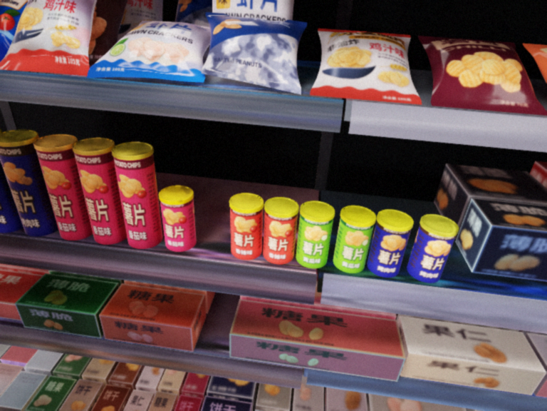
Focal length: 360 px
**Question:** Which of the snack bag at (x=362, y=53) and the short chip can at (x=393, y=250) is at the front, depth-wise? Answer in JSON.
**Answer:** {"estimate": "snack bag"}

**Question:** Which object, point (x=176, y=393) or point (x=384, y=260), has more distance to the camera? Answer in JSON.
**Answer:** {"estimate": "point (x=176, y=393)"}

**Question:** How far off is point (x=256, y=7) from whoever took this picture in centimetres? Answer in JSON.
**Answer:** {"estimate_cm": 61.5}

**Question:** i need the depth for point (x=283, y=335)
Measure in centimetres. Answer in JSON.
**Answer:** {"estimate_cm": 82.5}

